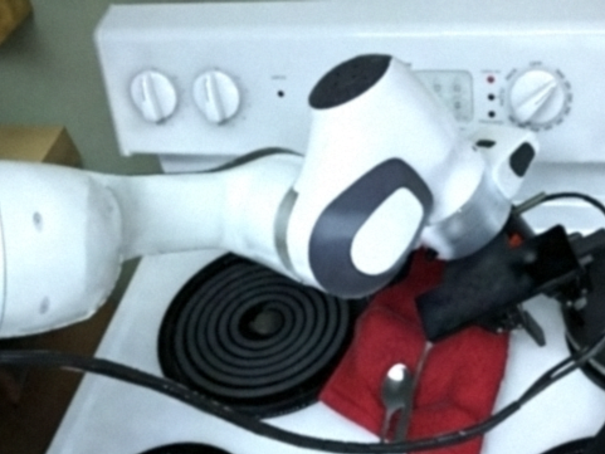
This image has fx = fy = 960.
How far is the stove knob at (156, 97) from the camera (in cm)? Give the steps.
Physical size ≈ 5.1 cm
Edge pixels: (139, 73), (168, 114)
Size in the image = √((168 − 139)² + (114 − 73)²) = 50 px
Depth = focal length × physical size / size in the image = 960 × 5.1 / 50 = 97.9 cm
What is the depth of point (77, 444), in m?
0.98
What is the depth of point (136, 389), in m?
1.01
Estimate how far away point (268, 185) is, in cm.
74.0
